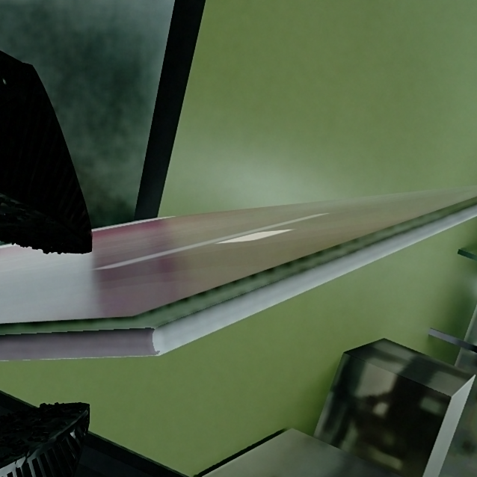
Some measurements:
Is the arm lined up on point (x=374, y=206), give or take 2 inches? no
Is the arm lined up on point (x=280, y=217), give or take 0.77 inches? no
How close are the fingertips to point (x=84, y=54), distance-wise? around 11 inches
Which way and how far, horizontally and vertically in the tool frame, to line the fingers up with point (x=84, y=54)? left 4 inches / up 5 inches
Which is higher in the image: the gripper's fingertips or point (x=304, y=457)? the gripper's fingertips
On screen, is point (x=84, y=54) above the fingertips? yes
